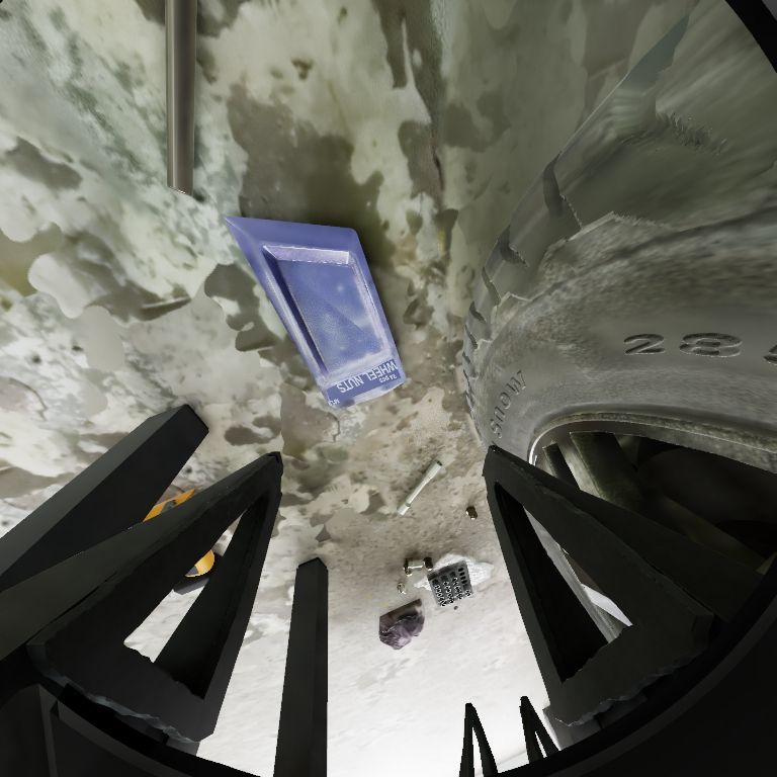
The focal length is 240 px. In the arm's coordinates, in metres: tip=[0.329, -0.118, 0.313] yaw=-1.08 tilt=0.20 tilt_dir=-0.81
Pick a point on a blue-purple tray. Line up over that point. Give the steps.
Blue-purple tray: at (303, 281)
Going straight down, the gripper lands at: (344, 323)
Offset right in the image ≈ -0.049 m
Offset up in the image ≈ 0.058 m
Image right, in the arm's axes = (cos(yaw), sin(yaw)) = (cos(-1.08), sin(-1.08)) = (0.471, -0.882)
Image up, in the arm's axes = (-sin(yaw), cos(yaw)) = (0.882, 0.471)
Move = offset right * image right + offset up * image up = -0.049 * (0.471, -0.882) + 0.058 * (0.882, 0.471) = (0.028, 0.071) m
Target = tip + move = (0.329, -0.118) + (0.028, 0.071) = (0.357, -0.047) m
Distance to move = sqrt(0.028^2 + 0.071^2) = 0.076 m
Already lined up (within 0.02 m)? 0.076 >= 0.02, so no
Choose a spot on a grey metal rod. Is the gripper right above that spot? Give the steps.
Grey metal rod: at (175, 24)
Going straight down, the gripper lands at: (344, 323)
Offset right in the image ≈ -0.121 m
Offset up in the image ≈ 0.264 m
Image right, in the arm's axes = (cos(yaw), sin(yaw)) = (cos(-1.08), sin(-1.08)) = (0.471, -0.882)
Image up, in the arm's axes = (-sin(yaw), cos(yaw)) = (0.882, 0.471)
Move = offset right * image right + offset up * image up = -0.121 * (0.471, -0.882) + 0.264 * (0.882, 0.471) = (0.176, 0.231) m
Target = tip + move = (0.329, -0.118) + (0.176, 0.231) = (0.505, 0.113) m
Distance to move = sqrt(0.176^2 + 0.231^2) = 0.290 m
Lined up (within 0.02 m)? 0.290 >= 0.02, so no
